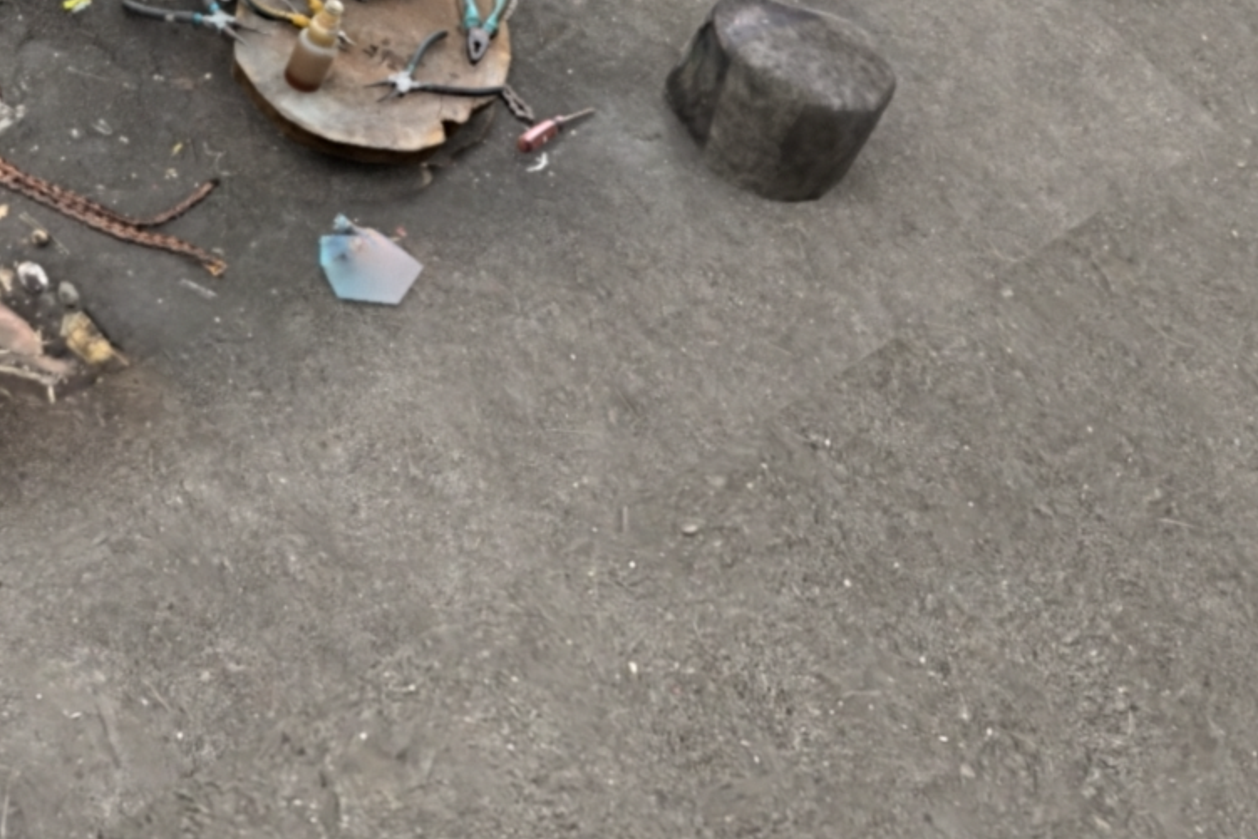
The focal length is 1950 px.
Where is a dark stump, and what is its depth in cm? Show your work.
Position in the image: (769, 84)
Edge pixels: (688, 39), (862, 148)
Apparent size = √((862 - 688)² + (148 - 39)²) = 205 px
Real size ≈ 23.3 cm
Depth = focal length × real size / apparent size = 1950 × 23.3 / 205 = 221.6 cm
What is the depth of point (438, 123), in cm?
196.0
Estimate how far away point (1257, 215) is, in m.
2.65
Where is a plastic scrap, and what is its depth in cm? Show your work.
Position in the image: (364, 278)
Edge pixels: (321, 237), (403, 296)
Apparent size = √((403 - 321)² + (296 - 237)²) = 101 px
Real size ≈ 9.6 cm
Depth = focal length × real size / apparent size = 1950 × 9.6 / 101 = 185.3 cm
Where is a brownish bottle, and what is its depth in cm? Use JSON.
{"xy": [309, 79], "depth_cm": 189.5}
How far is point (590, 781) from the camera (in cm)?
156.3
